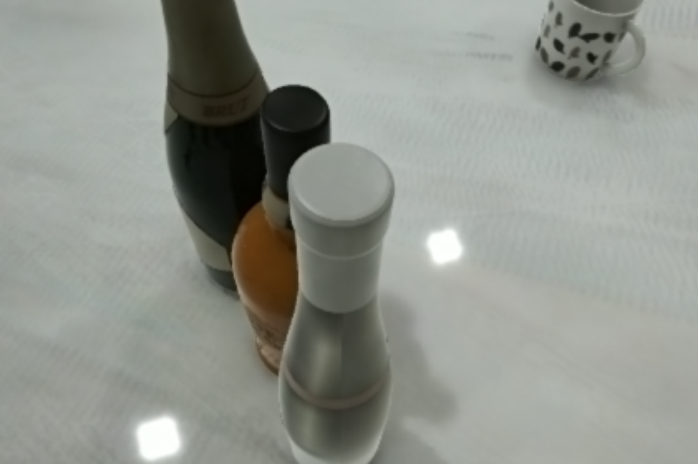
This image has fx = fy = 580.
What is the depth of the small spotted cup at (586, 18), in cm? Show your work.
Physical size ≈ 9.8 cm
Edges: (542, 18), (636, 18)
Size in pixels = 636 - 542 = 94 px
Depth = focal length · physical size / size in pixels = 580 · 9.8 / 94 = 60.5 cm
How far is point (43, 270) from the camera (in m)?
0.48
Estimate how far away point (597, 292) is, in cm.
53.2
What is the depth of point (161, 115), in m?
0.57
